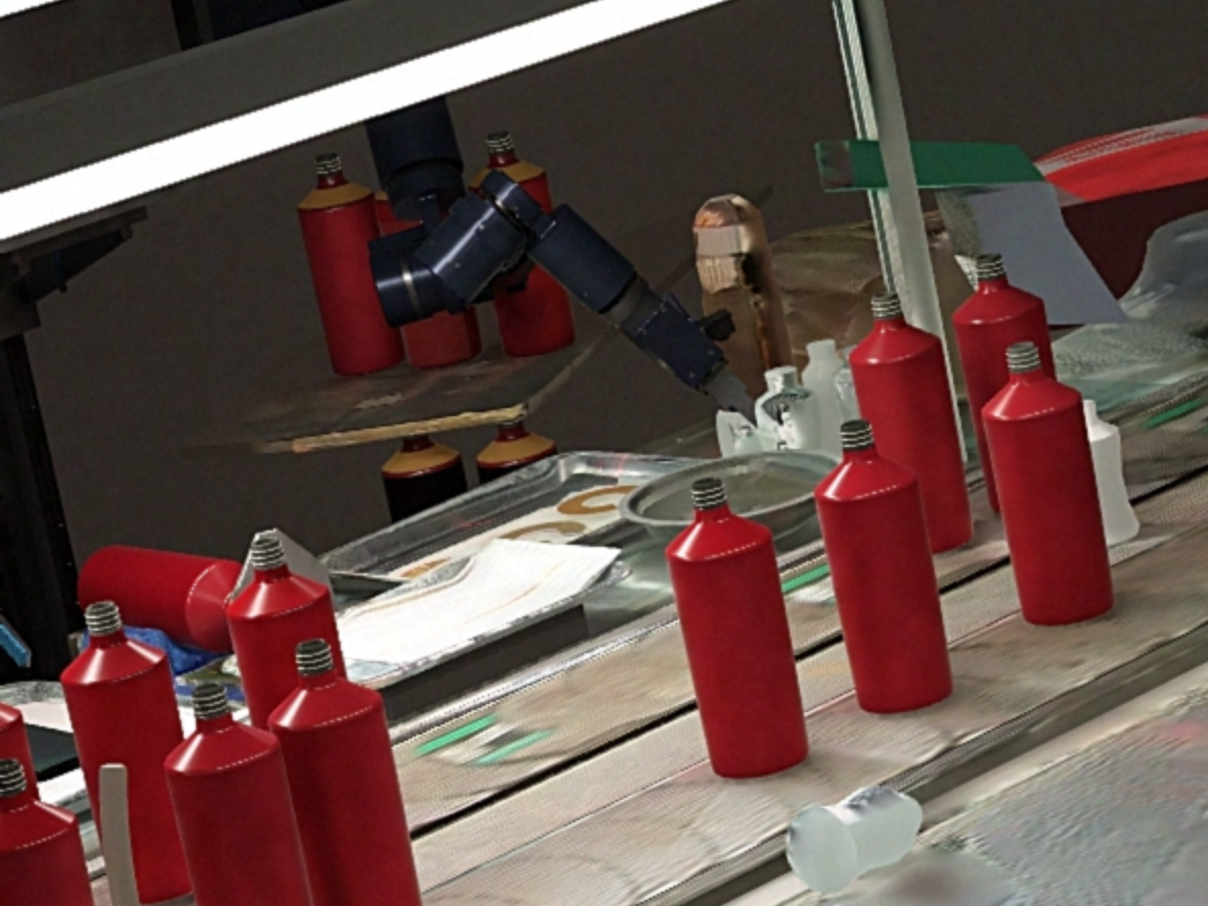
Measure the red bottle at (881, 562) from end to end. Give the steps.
Real size ≈ 21.9 cm
Edges: (853, 420), (911, 711)
Apparent size = √((911 - 853)² + (711 - 420)²) = 297 px
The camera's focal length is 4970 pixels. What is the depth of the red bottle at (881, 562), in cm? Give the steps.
Distance from the camera = focal length · real size / apparent size = 4970 · 21.9 / 297 = 366.5 cm
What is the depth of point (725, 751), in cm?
356.4
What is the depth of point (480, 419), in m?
4.609
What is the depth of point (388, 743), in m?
3.329
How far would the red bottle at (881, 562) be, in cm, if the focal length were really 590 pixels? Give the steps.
Distance from the camera = focal length · real size / apparent size = 590 · 21.9 / 297 = 43.5 cm
